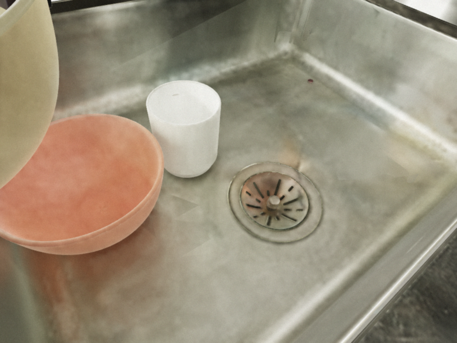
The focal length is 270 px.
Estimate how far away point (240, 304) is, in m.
0.251
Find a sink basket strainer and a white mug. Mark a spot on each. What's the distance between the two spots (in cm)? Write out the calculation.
Sink basket strainer: at (288, 202), depth ≈ 35.1 cm
White mug: at (178, 128), depth ≈ 26.8 cm
Offset in the image plane ≈ 15.1 cm
Depth offset = 35.1 − 26.8 = 8.3 cm
Total distance = √(offset in the image plane² + depth offset²) = √(15.1² + 8.3²) = 17.2 cm
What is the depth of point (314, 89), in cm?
48.0
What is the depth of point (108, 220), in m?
0.291
